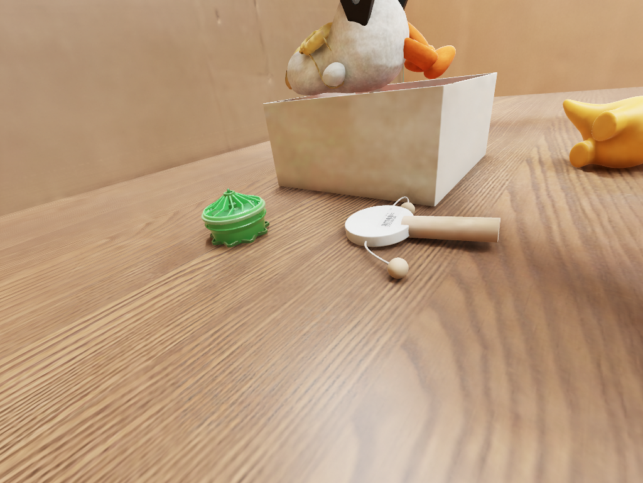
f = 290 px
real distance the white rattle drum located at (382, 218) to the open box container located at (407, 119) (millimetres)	83
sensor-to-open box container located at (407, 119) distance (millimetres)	230
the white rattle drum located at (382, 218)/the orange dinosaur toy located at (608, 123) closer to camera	white rattle drum
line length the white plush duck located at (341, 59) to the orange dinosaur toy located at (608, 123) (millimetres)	235
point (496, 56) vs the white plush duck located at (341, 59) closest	white plush duck located at (341, 59)
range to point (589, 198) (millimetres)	231
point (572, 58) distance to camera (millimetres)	829
